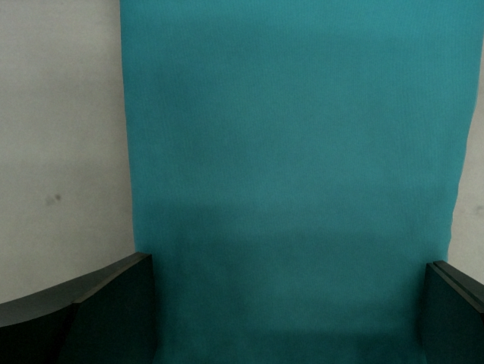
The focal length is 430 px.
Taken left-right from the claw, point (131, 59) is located 43 mm to the left.
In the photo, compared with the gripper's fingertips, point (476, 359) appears lower.
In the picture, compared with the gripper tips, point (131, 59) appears higher.
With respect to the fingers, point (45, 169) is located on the left.
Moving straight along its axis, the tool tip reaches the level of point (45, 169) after 35 mm.
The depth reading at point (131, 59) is 115 mm.
